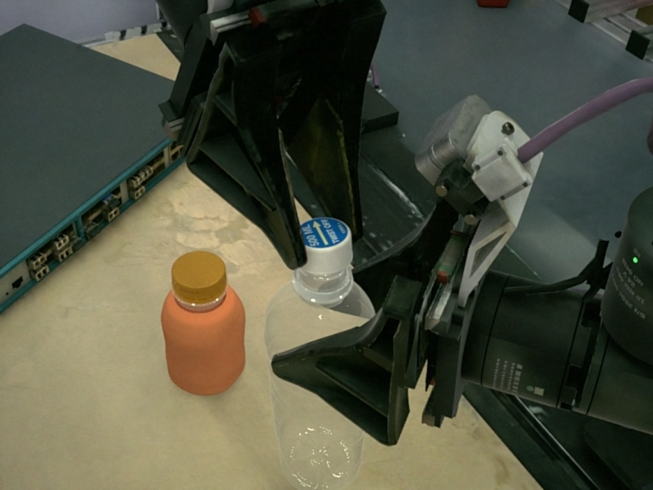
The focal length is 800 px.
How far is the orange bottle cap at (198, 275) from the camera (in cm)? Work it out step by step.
Actual size: about 3.9 cm
Edges: (171, 275), (226, 275)
Size in pixels = 226 - 171 = 55 px
Depth = focal length * actual size / size in pixels = 800 * 3.9 / 55 = 56.7 cm
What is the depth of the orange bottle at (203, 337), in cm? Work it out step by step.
Actual size: about 6.1 cm
Edges: (165, 341), (244, 334)
Size in pixels = sqrt((244 - 165)^2 + (341 - 334)^2) = 79 px
Depth = focal length * actual size / size in pixels = 800 * 6.1 / 79 = 61.8 cm
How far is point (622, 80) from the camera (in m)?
1.033
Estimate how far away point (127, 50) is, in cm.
102.2
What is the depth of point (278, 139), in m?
0.363
